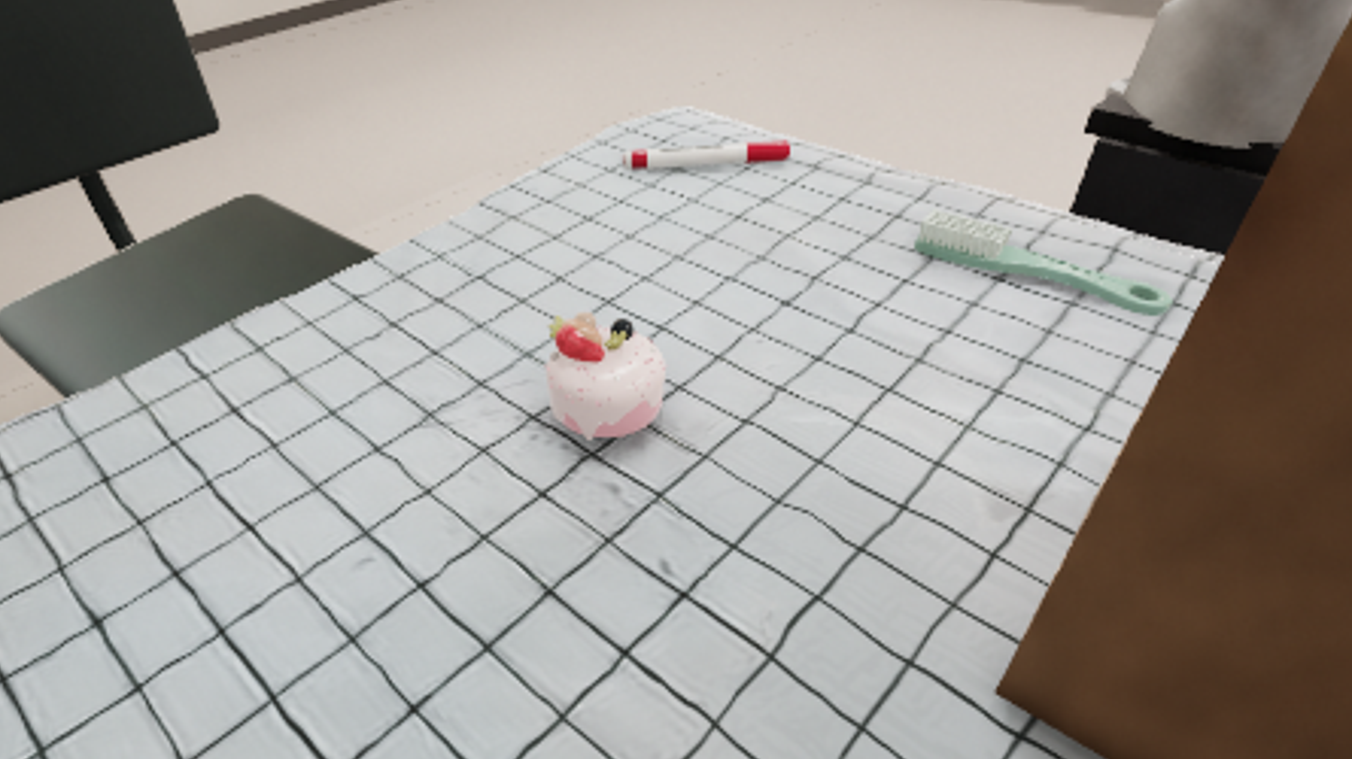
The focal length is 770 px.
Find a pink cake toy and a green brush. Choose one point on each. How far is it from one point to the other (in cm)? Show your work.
Pink cake toy: pixel (621, 368), depth ≈ 41.8 cm
Green brush: pixel (949, 241), depth ≈ 54.4 cm
Difference in the image plane ≈ 25.3 cm
Depth difference = 54.4 - 41.8 = 12.6 cm
Total distance = √(difference in the image plane² + depth difference²) = √(25.3² + 12.6²) = 28.3 cm
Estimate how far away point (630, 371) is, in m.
0.417
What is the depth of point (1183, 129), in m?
0.647
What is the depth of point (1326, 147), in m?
0.179
